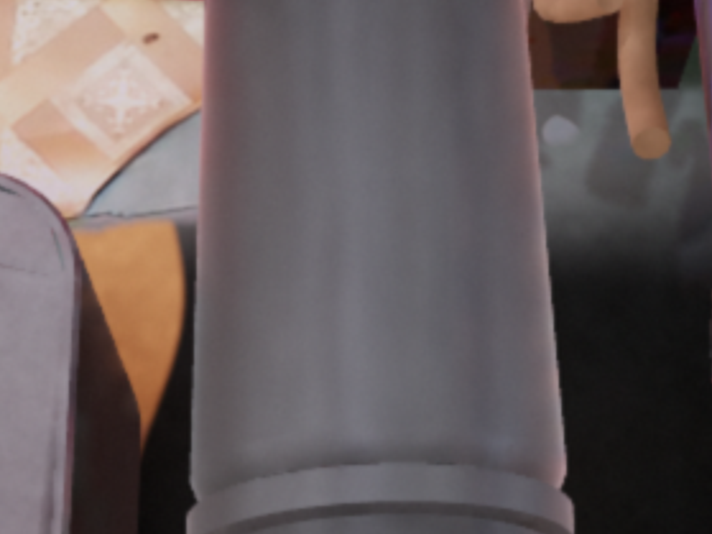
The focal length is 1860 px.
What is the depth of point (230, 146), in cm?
15.9
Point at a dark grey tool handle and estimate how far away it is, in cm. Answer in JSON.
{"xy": [361, 144], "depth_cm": 15.3}
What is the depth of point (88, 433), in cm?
74.3
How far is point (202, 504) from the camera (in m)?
0.150
